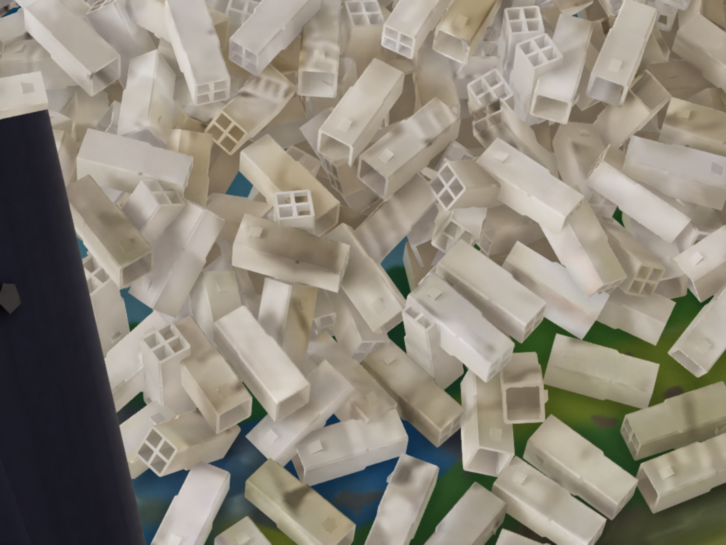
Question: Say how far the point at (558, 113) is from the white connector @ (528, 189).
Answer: 1.0 in

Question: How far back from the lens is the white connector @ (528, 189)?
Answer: 23.5 in

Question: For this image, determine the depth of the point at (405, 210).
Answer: 23.6 in

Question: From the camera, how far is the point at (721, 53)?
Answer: 24.6 in

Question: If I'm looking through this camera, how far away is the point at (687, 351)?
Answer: 23.4 in

